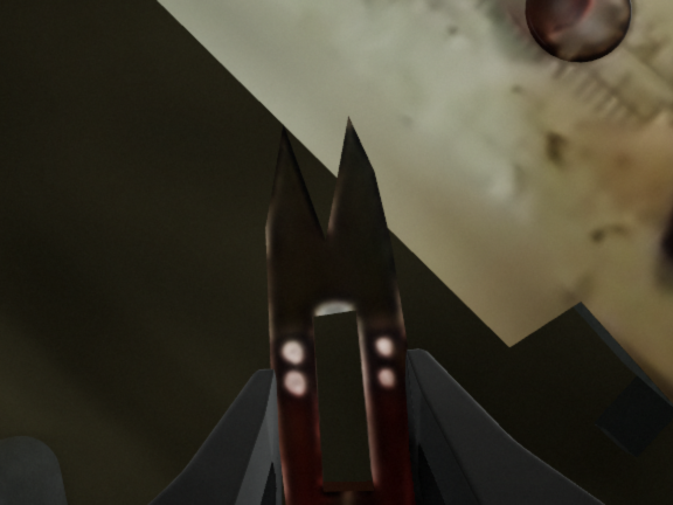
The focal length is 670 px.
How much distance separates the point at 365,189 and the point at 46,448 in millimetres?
814

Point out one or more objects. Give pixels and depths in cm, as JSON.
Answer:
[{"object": "thread snips", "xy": [348, 261], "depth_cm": 11.1}]

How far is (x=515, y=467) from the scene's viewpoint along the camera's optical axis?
0.07 meters

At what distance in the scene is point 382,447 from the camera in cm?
10.9

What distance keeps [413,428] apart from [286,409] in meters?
0.02

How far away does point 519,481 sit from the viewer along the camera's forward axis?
6.6 centimetres

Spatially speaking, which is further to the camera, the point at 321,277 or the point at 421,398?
the point at 321,277

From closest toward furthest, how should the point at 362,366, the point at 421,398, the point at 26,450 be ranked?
the point at 421,398 → the point at 362,366 → the point at 26,450

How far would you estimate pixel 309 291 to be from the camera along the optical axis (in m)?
0.11

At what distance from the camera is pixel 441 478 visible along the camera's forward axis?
81 millimetres

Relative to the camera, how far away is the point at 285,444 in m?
0.11

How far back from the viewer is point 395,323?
4.36 inches

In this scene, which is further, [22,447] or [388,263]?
[22,447]

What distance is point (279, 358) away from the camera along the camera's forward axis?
110 mm

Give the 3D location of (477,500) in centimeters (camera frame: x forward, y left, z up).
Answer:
(6.4, -1.3, -2.3)

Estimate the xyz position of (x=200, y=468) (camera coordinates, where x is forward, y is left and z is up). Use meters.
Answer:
(0.076, 0.016, -0.025)

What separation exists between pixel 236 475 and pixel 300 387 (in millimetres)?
36
